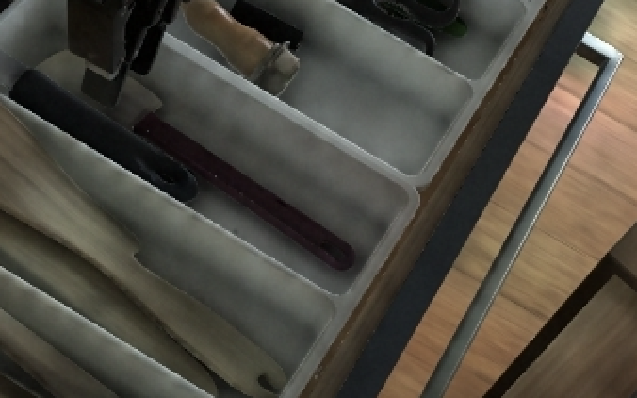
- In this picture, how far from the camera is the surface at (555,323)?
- roughly 79.5 cm
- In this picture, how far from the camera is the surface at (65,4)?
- roughly 72.4 cm
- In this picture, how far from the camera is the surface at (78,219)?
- roughly 64.1 cm
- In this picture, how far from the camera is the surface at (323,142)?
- roughly 68.8 cm
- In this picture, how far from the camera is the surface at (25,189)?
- roughly 63.8 cm
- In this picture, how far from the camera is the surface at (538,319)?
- roughly 156.7 cm
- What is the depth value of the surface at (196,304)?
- roughly 64.5 cm
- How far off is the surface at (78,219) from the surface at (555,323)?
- roughly 35.8 cm
